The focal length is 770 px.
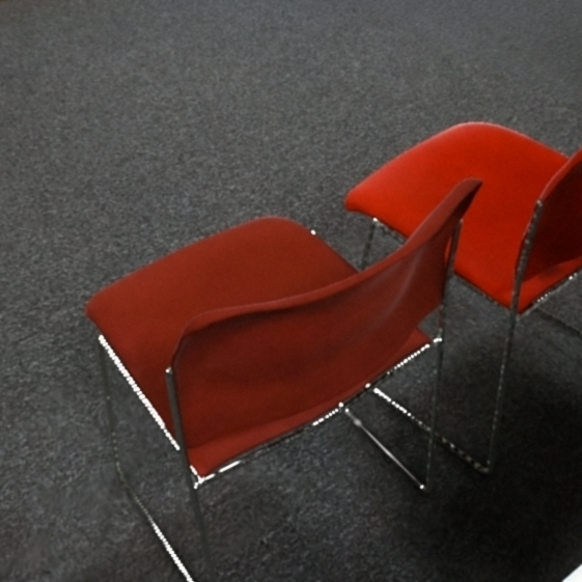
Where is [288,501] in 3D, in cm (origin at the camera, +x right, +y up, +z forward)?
(-0.5, -41.5, 153.0)

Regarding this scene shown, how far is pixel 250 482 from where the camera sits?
1.561 metres

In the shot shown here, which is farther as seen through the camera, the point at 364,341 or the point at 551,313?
the point at 551,313

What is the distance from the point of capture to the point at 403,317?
113.6 cm

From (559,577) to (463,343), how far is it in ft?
1.888

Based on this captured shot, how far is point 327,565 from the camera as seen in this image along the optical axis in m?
1.431

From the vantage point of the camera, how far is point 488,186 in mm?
1539

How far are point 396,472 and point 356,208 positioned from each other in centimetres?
54.0

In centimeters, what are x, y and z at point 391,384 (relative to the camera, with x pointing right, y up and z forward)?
(22.4, -20.9, 174.5)

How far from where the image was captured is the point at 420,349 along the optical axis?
1.258 meters

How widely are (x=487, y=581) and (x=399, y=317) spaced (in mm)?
588

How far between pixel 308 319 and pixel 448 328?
39.32 inches

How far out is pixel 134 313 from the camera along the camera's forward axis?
1.258 metres

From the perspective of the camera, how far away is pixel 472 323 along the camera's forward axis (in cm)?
188.1

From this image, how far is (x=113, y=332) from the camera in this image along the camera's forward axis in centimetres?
123.3

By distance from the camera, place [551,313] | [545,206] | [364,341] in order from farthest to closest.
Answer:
[551,313], [545,206], [364,341]

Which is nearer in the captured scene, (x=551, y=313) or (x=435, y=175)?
(x=435, y=175)
